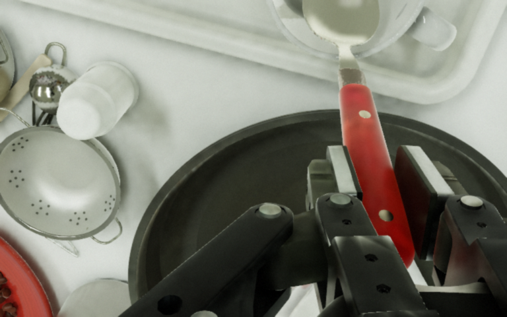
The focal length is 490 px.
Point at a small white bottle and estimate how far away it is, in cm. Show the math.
Location: (117, 88)
Edge pixels: (81, 75), (122, 114)
Size in pixels = √((122 - 81)² + (114 - 75)²) = 57 px
Real size ≈ 3.8 cm
Depth = focal length · real size / size in pixels = 490 · 3.8 / 57 = 32.7 cm
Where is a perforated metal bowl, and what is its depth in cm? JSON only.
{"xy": [77, 185], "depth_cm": 39.9}
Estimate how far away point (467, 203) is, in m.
0.122
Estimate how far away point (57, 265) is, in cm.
44.7
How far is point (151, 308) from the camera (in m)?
0.090
